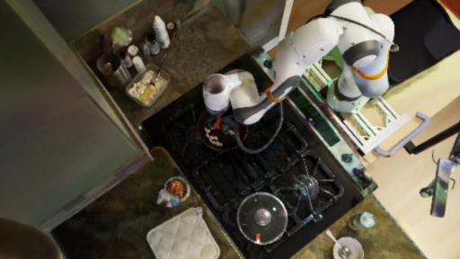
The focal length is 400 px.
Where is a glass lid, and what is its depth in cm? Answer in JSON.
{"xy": [270, 212], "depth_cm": 150.9}
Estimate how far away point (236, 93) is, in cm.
130.0
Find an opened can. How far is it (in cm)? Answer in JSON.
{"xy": [172, 199], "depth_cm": 136.9}
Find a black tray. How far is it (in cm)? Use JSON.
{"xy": [443, 33], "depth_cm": 168.8}
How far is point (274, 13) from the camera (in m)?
2.441
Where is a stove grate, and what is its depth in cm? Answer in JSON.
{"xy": [297, 135], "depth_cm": 165.9}
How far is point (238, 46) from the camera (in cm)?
181.2
